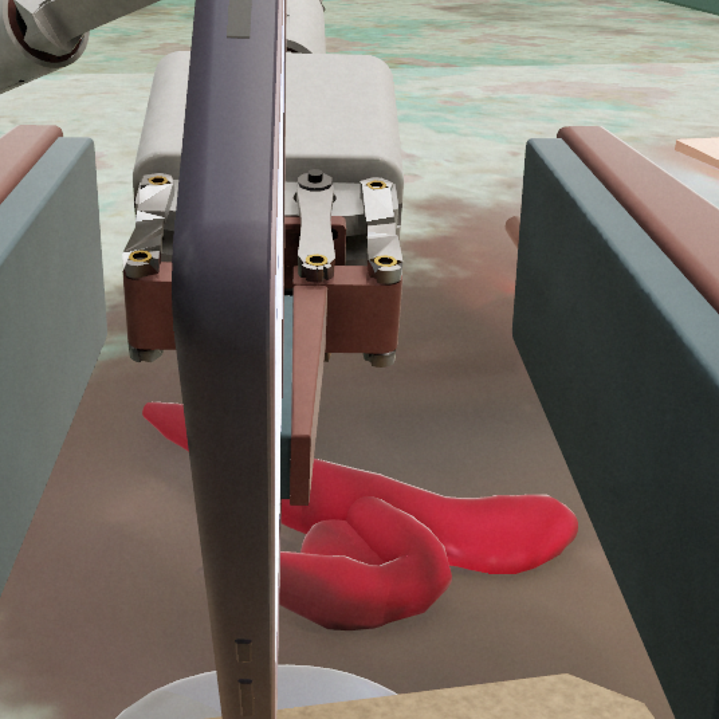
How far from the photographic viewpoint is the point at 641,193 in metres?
0.086

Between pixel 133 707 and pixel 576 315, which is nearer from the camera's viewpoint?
pixel 576 315

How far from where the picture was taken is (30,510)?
8.0 cm

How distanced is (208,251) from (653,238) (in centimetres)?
5.0

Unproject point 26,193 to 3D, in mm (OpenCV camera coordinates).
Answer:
(-25, -12, 86)

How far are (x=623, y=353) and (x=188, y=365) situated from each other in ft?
0.193

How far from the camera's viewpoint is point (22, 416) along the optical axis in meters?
0.078

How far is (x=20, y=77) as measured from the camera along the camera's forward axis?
0.648 metres

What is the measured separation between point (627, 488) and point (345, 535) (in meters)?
1.056

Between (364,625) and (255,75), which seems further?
(364,625)

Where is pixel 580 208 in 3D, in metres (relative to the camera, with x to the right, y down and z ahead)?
(0.016, -0.011, 0.086)

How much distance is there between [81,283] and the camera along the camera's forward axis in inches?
3.88

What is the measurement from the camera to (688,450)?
6.2cm

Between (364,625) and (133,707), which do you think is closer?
(133,707)

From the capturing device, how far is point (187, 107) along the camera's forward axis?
128 mm

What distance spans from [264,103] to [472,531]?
1.042 meters

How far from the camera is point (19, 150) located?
95mm

